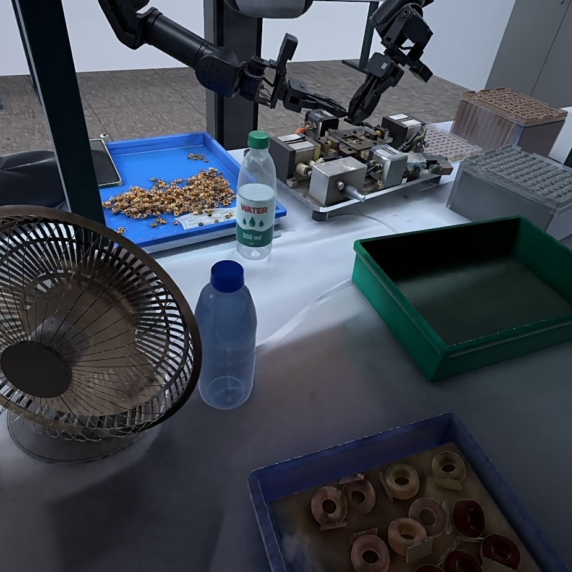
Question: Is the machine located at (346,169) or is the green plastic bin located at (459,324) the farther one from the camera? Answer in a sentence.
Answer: Depth comparison of the machine located at (346,169) and the green plastic bin located at (459,324): the farther is the machine.

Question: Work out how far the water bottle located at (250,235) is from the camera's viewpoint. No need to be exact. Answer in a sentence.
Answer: The distance between the lens and the water bottle located at (250,235) is 76 cm.

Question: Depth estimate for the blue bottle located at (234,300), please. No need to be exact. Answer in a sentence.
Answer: In camera coordinates, the blue bottle located at (234,300) has a depth of 46 cm.

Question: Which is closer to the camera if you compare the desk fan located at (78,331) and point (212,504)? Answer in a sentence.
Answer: Between the desk fan located at (78,331) and point (212,504), the one that comes first in depth is the desk fan located at (78,331).

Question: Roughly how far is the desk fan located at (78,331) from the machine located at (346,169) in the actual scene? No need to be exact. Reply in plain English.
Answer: Straight-line distance, the desk fan located at (78,331) to the machine located at (346,169): 63 cm.

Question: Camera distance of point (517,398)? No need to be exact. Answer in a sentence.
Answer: The camera sees point (517,398) at a depth of 61 cm.

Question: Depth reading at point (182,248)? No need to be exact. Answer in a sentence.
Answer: Point (182,248) sits 82 cm from the camera.

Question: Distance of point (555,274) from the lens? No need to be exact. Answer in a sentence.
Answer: The depth of point (555,274) is 80 cm.

